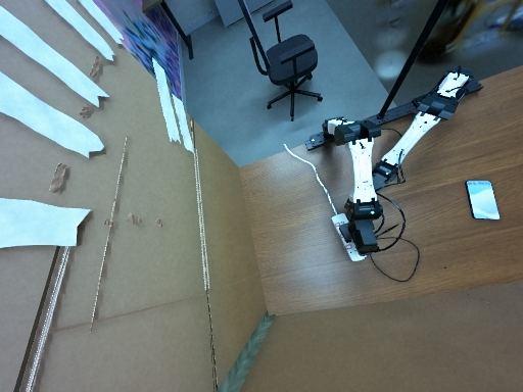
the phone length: 15.6cm
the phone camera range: 65.2cm
